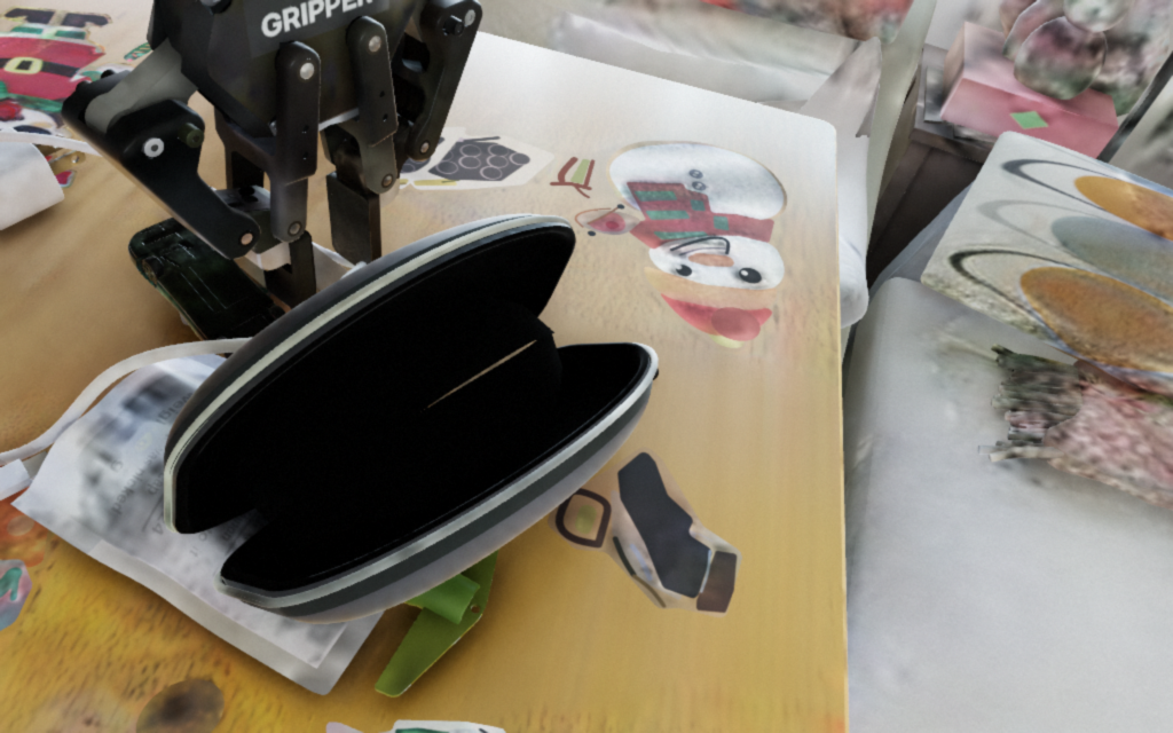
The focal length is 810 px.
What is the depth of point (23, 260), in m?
0.313
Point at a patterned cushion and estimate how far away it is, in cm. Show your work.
Pixel: (1061, 233)
Endpoints: (1043, 343), (1126, 171)
Size in the image = √((1126 - 1043)² + (343 - 171)²) = 191 px
True size ≈ 26.9 cm
Depth = focal length · true size / size in the image = 810 · 26.9 / 191 = 114.1 cm
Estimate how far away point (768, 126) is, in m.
0.470
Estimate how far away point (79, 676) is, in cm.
22.0
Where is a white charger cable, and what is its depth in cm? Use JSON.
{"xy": [21, 471], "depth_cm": 23.4}
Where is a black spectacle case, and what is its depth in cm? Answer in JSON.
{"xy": [330, 407], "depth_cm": 23.1}
